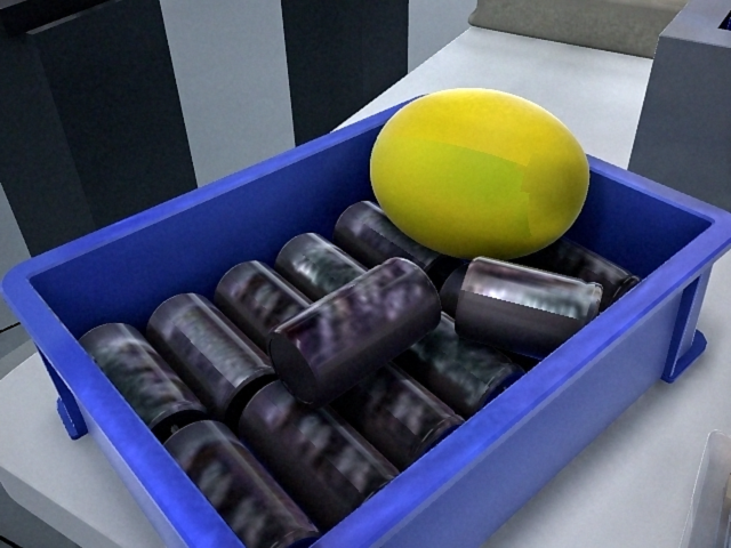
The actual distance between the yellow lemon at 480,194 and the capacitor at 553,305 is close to 2 in.
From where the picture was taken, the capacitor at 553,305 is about 8 in away.
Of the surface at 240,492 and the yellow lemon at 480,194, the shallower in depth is the surface at 240,492.
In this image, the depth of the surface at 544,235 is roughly 9 in.
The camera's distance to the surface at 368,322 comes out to 8 in.
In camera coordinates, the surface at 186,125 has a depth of 83 in.
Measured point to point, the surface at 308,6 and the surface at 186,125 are 47 in apart.
